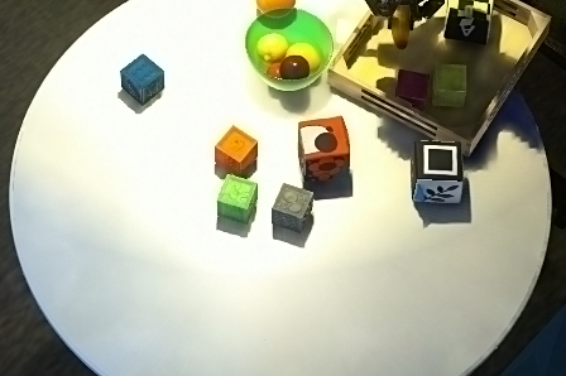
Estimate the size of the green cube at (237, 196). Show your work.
Actual size ≈ 7.2 cm
Endpoints: (230, 219), (243, 179)
Size in pixels = √((243 − 230)² + (219 − 179)²) = 42 px
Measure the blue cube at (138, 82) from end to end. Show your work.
Actual size ≈ 7.2 cm
Endpoints: (128, 93), (157, 64)
Size in pixels = √((157 − 128)² + (93 − 64)²) = 41 px
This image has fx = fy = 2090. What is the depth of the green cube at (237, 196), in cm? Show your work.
Distance from the camera = focal length × actual size / size in pixels = 2090 × 7.2 / 42 = 358.3 cm
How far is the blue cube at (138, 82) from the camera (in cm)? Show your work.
Distance from the camera = focal length × actual size / size in pixels = 2090 × 7.2 / 41 = 367.0 cm
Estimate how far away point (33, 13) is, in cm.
497.0
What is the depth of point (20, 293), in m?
4.576
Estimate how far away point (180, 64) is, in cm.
364.7
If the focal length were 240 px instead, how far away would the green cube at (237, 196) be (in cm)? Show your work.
Distance from the camera = focal length × actual size / size in pixels = 240 × 7.2 / 42 = 41.1 cm
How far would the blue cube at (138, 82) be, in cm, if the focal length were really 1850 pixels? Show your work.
Distance from the camera = focal length × actual size / size in pixels = 1850 × 7.2 / 41 = 324.9 cm
